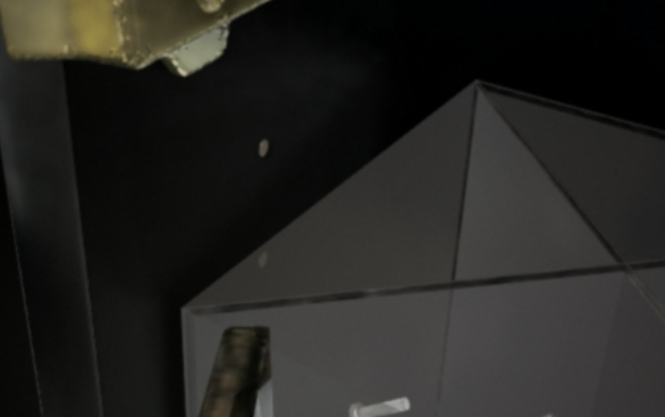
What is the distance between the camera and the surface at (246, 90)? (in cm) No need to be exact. ~22 cm
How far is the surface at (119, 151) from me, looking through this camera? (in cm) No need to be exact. ~18 cm
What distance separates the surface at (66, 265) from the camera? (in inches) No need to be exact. ~7 in
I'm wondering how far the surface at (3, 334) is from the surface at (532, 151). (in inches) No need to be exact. ~7 in
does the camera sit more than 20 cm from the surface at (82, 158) no
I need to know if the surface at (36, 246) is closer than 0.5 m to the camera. yes
